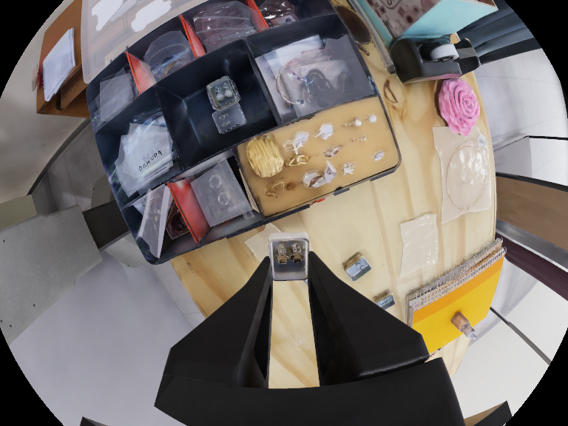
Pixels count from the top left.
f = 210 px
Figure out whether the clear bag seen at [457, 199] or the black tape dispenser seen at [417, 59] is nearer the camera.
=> the black tape dispenser
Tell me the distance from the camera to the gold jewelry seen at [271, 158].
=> 12.8 cm
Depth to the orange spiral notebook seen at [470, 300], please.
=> 21.2 cm
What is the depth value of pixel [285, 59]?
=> 13.4 cm
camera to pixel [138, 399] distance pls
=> 60.2 cm
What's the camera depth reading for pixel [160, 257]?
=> 15.9 cm
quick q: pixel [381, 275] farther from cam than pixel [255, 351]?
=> yep
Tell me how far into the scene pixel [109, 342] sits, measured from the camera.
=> 65.6 cm
